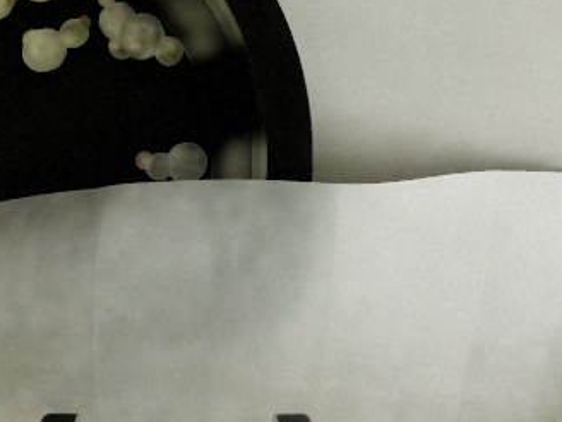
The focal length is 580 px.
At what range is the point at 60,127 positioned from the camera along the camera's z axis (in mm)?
177

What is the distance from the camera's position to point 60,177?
180 mm

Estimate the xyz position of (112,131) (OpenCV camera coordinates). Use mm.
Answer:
(-53, -26, 179)

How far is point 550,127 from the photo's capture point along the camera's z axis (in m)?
0.192

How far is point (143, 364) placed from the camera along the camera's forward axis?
0.131 m

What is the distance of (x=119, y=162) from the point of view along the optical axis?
0.591 ft

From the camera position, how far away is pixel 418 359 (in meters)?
0.160

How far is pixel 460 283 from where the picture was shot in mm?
163

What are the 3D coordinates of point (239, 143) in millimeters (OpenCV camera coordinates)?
(-11, -18, 156)

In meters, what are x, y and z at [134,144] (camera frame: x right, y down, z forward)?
(-0.046, -0.021, 0.180)

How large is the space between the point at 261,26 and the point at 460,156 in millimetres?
94

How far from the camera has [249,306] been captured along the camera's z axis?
0.133 meters

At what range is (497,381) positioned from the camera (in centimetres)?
18.7
